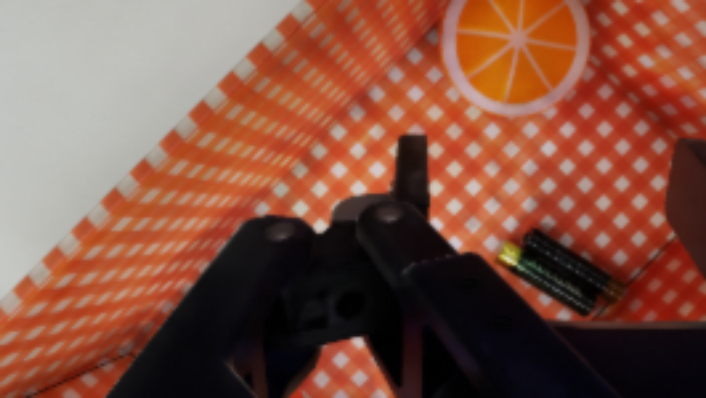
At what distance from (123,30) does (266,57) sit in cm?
12.5

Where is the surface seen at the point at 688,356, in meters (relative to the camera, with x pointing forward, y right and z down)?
(0.093, 0.046, 0.021)

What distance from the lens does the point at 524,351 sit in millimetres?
85

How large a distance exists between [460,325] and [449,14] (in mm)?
167

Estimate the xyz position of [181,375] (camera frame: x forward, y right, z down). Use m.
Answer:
(0.090, -0.020, 0.021)

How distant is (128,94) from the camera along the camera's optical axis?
0.285 m

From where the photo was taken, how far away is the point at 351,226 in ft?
0.434

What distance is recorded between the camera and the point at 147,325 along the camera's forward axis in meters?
0.290

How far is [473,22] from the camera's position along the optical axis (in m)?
0.232

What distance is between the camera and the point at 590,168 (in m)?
0.275

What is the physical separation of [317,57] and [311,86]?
1.7cm

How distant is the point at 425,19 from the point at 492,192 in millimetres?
74

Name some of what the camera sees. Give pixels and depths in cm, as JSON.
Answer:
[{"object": "battery", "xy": [593, 279], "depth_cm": 26.9}, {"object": "halved toy orange", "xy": [534, 54], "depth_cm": 23.1}]

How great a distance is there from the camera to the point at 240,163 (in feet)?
0.751

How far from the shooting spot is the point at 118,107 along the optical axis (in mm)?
286
